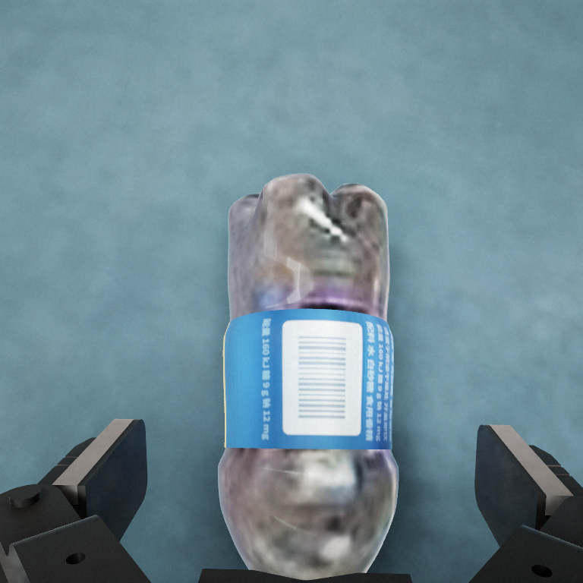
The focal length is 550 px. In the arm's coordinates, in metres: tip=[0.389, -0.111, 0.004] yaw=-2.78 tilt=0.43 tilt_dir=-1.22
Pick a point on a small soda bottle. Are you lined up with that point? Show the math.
Small soda bottle: at (333, 342)
Where the gripper would land: (309, 447)
Offset right in the image: about 0.007 m
Offset up in the image: about 0.029 m
Image right, in the arm's axes = (cos(yaw), sin(yaw)) = (cos(-2.78), sin(-2.78)) = (-0.935, -0.354)
Image up, in the arm's axes = (-sin(yaw), cos(yaw)) = (0.354, -0.935)
Move = offset right * image right + offset up * image up = 0.007 * (-0.935, -0.354) + 0.029 * (0.354, -0.935) = (0.004, -0.030) m
Goal = tip + move = (0.389, -0.111) + (0.004, -0.030) = (0.393, -0.141) m
Length of the move = sqrt(0.004^2 + (-0.030)^2) = 0.030 m
Lined up (within 0.02 m)? 0.030 >= 0.02, so no
